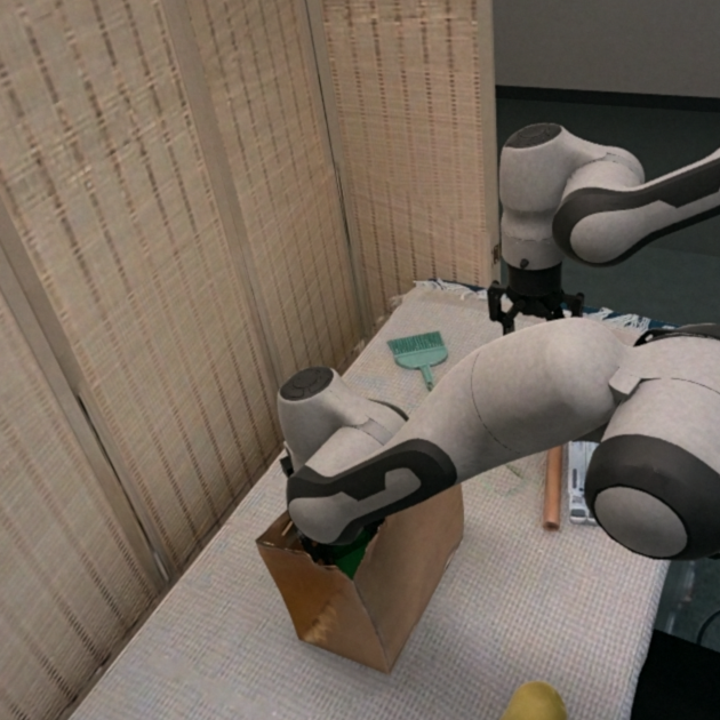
> Looking at this photo, what's the depth of the brown wooden stick at 553,469?
134.9cm
> Give me the range from the camera to the brown paper bag at 359,608.
101.8cm
> Looking at this photo, what's the depth of the spot at pixel 586,246?
86.2cm
> Depth of the teal small brush at 437,354 from the viewer?
166.8cm
> what's the real distance the spot at pixel 633,388 to the teal small brush at 437,354
107.7cm
> How much distance separates the camera from the spot at pixel 426,605?
120.5cm
